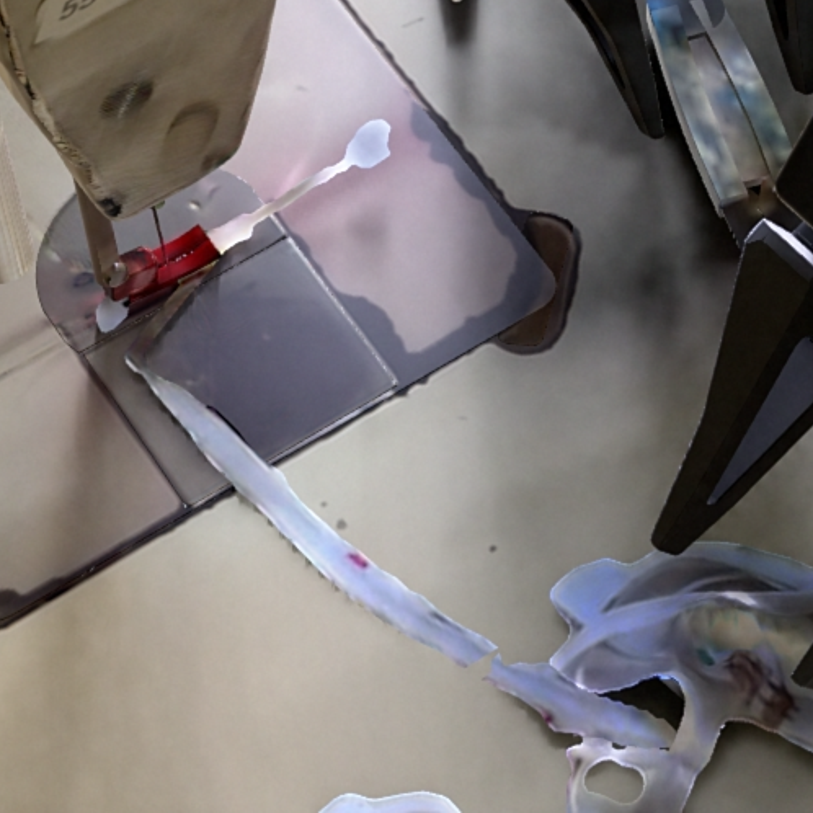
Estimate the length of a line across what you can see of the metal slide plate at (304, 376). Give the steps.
True size ~ 4.5 cm
Edge pixels: (204, 403), (340, 305)
Size in pixels = sqrt((340 - 204)**2 + (403 - 305)**2) = 168 px
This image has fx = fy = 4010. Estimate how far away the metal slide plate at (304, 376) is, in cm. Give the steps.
Distance = focal length * true size / size in pixels = 4010 * 4.5 / 168 = 107.4 cm
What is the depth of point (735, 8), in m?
1.107
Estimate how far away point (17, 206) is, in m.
0.876
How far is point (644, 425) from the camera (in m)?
1.036
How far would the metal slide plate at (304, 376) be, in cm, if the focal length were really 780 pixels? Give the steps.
Distance = focal length * true size / size in pixels = 780 * 4.5 / 168 = 20.9 cm
